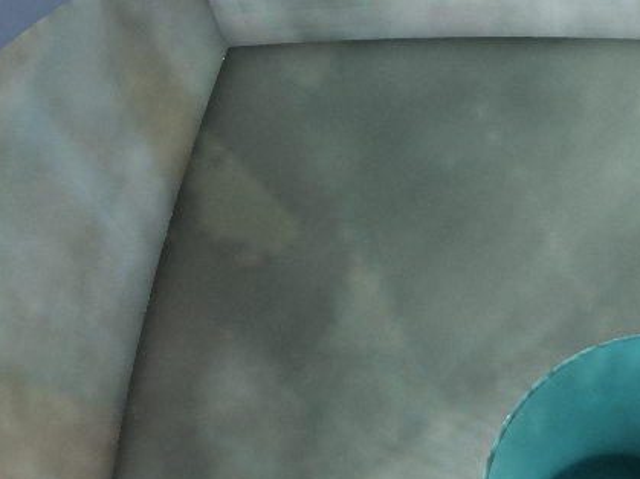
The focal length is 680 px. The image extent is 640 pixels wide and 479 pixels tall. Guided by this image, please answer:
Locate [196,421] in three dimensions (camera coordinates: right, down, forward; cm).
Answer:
(-4.7, 6.5, 23.8)

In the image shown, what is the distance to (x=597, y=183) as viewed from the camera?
0.249 m

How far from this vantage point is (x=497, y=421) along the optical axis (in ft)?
0.696

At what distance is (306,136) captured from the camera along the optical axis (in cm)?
29.5

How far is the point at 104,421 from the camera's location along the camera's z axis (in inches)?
9.24

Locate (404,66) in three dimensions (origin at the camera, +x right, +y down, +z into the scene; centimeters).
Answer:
(3.7, -8.0, 30.5)

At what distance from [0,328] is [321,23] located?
0.677 ft

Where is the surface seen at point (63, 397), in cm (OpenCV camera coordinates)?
(-8.7, 5.1, 21.2)

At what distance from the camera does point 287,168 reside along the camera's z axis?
0.944ft

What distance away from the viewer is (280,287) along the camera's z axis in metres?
0.258

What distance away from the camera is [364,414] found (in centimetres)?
22.5

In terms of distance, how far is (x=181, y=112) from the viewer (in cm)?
29.5

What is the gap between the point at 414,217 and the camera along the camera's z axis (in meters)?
0.261

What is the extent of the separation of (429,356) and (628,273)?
0.079 metres
